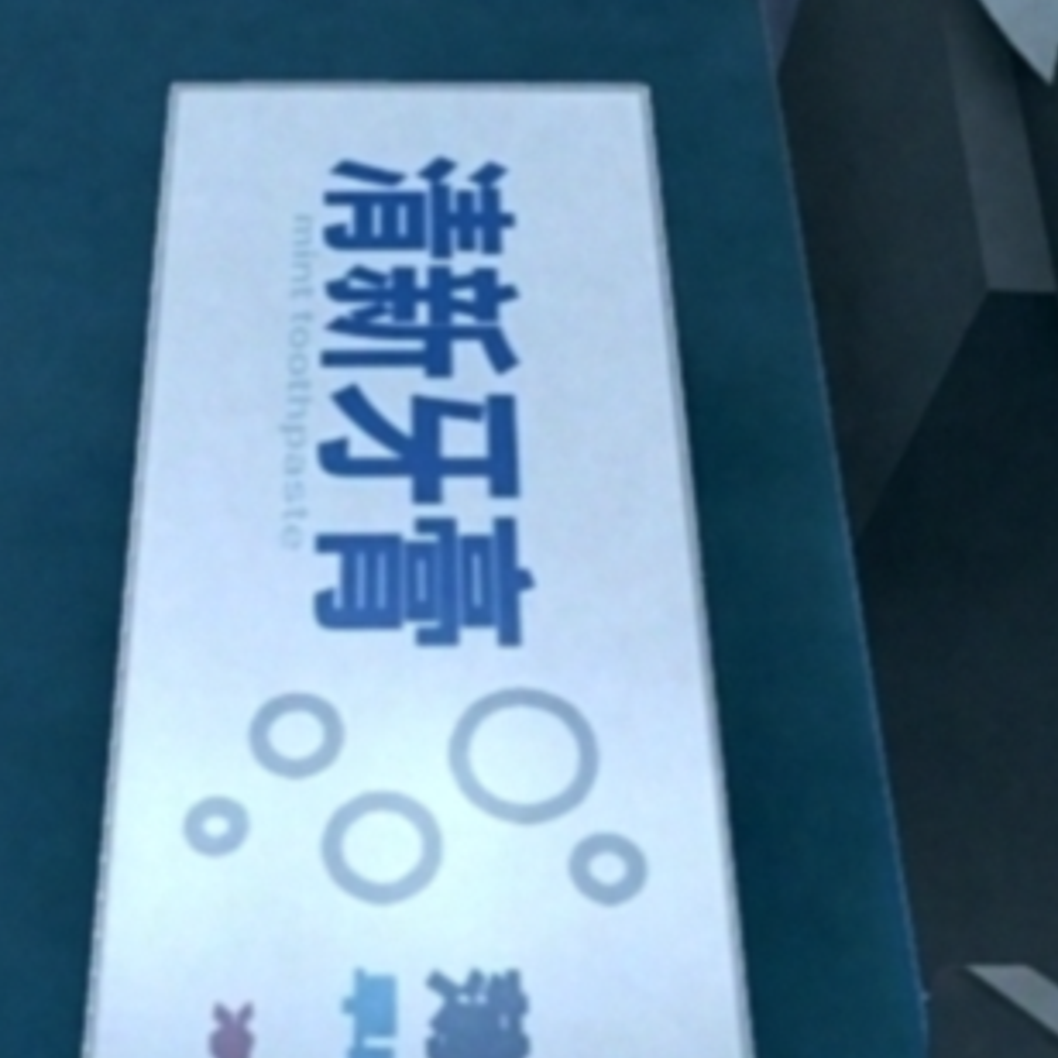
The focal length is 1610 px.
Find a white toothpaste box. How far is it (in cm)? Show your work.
Position in the image: (338, 970)
Edges: (113, 705), (717, 705)
Apparent span = 717 - 113 = 604 px
True span ≈ 5.7 cm
Depth = focal length * true span / apparent span = 1610 * 5.7 / 604 = 15.2 cm
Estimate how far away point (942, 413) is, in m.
0.26
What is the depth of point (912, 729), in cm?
35.8
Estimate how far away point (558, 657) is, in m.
0.15
